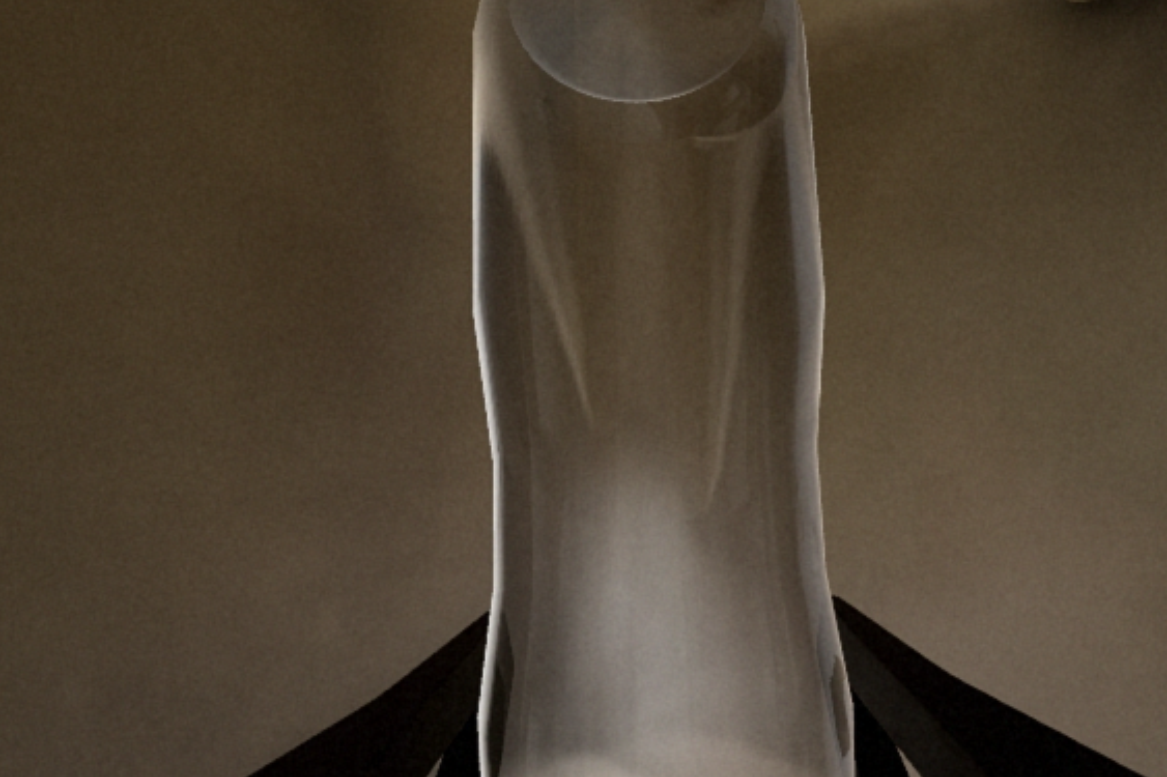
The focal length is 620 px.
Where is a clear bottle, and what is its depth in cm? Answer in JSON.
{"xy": [645, 593], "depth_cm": 7.7}
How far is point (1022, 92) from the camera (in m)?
0.19
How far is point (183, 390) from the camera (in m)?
0.12
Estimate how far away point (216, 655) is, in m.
0.12
